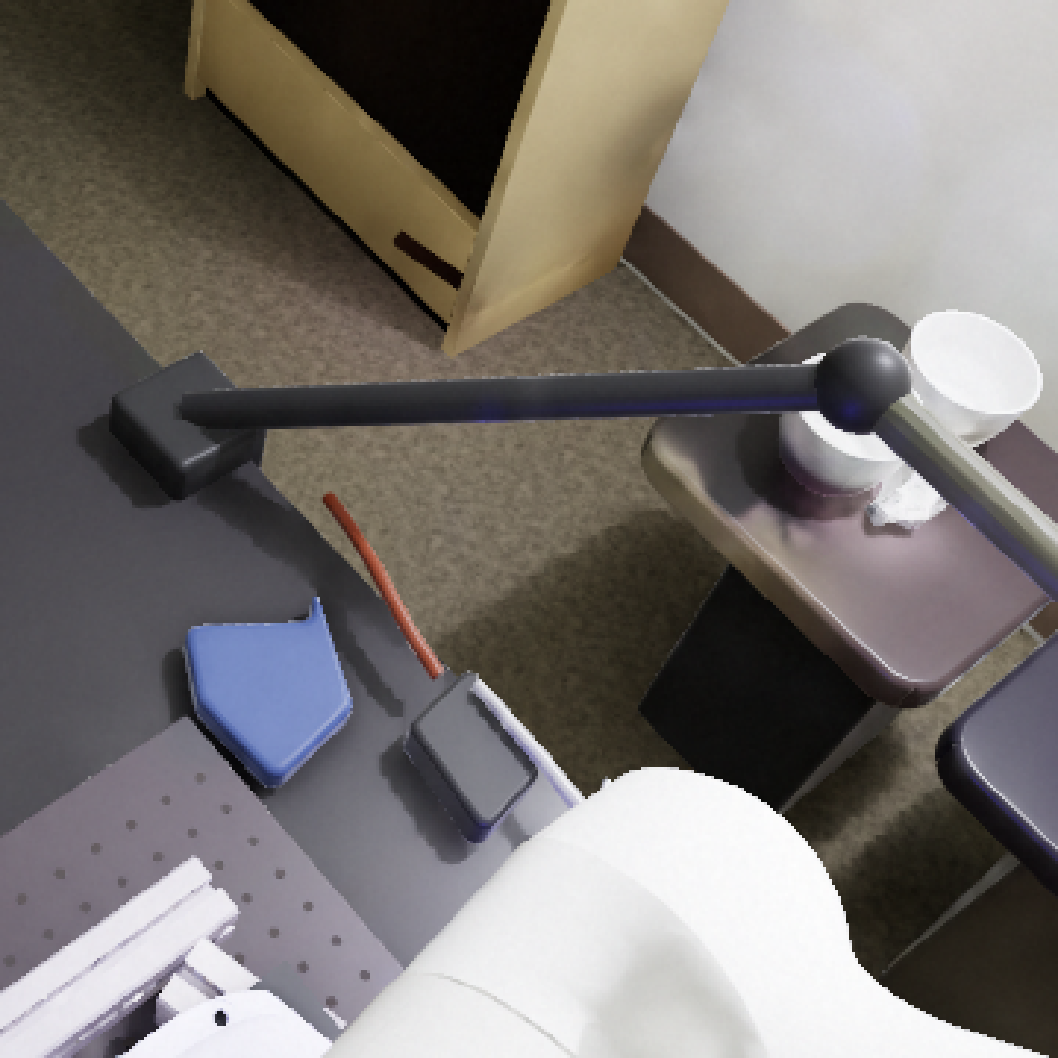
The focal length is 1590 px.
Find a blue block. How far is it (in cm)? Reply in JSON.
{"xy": [248, 668], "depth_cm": 97.6}
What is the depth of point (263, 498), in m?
1.081
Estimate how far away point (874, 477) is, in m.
1.497
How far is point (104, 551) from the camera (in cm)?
103.5
